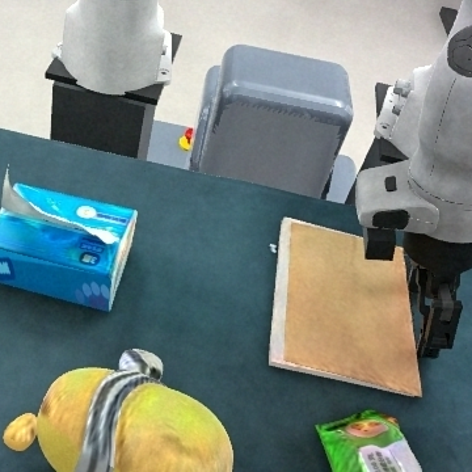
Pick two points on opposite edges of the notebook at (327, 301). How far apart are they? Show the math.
Actual size: about 15.2 cm
Opposite edges: (275, 290), (411, 320)
Size in pixels = sqrt((411 - 275)^2 + (320 - 290)^2) = 139 px
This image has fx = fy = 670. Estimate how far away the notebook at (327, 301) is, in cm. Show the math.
Depth = focal length * actual size / size in pixels = 670 * 15.2 / 139 = 73.3 cm
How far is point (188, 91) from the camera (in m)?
2.38
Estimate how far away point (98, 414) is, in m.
0.51
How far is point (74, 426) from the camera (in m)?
0.51
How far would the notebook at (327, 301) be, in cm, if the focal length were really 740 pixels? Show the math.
Depth = focal length * actual size / size in pixels = 740 * 15.2 / 139 = 80.9 cm
